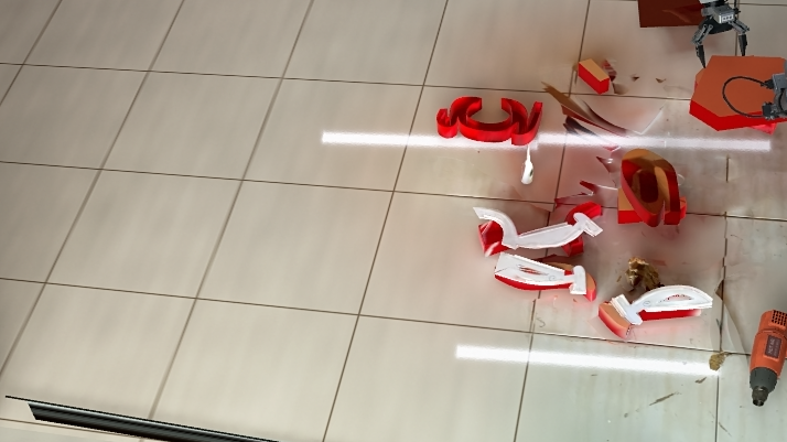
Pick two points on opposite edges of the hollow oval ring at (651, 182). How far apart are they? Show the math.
Actual size ≈ 12.7 cm
Edge pixels: (623, 190), (677, 183)
Size in pixels = √((677 − 623)² + (190 − 183)²) = 54 px
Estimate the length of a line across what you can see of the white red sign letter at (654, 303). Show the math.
Actual size ≈ 20.4 cm
Edge pixels: (617, 311), (707, 294)
Size in pixels = √((707 − 617)² + (311 − 294)²) = 92 px
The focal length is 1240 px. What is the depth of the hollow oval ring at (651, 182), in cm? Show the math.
Depth = focal length × actual size / size in pixels = 1240 × 12.7 / 54 = 291.6 cm
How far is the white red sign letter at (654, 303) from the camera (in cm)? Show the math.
Depth = focal length × actual size / size in pixels = 1240 × 20.4 / 92 = 275.0 cm
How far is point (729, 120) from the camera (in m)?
3.027
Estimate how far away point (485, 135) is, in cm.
325.2
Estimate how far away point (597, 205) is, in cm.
302.1
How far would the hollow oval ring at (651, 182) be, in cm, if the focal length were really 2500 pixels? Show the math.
Depth = focal length × actual size / size in pixels = 2500 × 12.7 / 54 = 588.0 cm
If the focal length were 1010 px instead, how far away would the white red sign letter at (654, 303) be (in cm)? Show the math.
Depth = focal length × actual size / size in pixels = 1010 × 20.4 / 92 = 224.0 cm
